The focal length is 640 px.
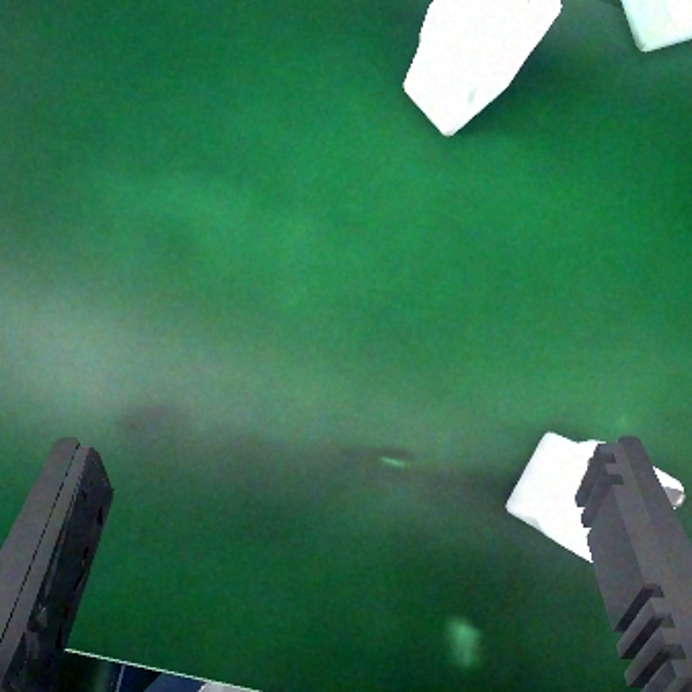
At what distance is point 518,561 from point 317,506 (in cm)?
9.4

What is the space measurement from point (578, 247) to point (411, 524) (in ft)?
0.487

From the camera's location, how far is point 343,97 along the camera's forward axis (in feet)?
0.956

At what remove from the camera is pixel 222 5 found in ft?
0.952

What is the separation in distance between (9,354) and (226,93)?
0.486ft

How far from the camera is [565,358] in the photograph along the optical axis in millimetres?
291

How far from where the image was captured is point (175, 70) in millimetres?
287

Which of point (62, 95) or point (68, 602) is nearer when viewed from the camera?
point (68, 602)

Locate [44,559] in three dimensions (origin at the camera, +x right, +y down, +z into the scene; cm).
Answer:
(-4.3, 3.0, 9.1)

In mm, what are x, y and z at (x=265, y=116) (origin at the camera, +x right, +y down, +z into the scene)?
(-36, -103, 288)

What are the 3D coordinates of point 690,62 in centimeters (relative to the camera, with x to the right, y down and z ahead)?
(16.5, -13.5, 30.4)

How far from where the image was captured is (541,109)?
29.7cm

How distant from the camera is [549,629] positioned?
283 millimetres

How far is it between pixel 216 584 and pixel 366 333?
127 mm

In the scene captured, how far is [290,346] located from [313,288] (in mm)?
28

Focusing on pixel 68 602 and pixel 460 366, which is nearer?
pixel 68 602

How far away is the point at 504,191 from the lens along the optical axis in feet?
0.964

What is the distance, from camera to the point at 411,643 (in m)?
0.278

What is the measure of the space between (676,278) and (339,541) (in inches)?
7.78

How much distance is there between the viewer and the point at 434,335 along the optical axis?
0.287 m

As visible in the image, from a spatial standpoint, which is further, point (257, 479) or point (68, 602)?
point (257, 479)
